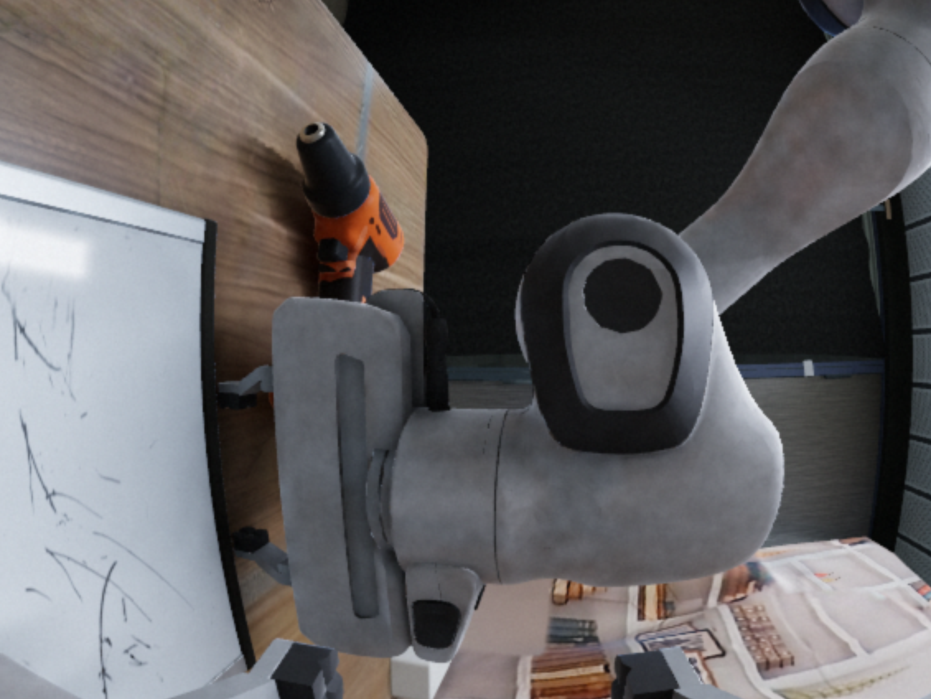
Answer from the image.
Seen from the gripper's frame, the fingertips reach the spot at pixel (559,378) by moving 3 cm to the right, 6 cm up and 10 cm forward.
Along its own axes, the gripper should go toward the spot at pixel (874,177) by 23 cm to the right and 17 cm up.
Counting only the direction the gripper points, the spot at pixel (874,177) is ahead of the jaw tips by 13 cm.
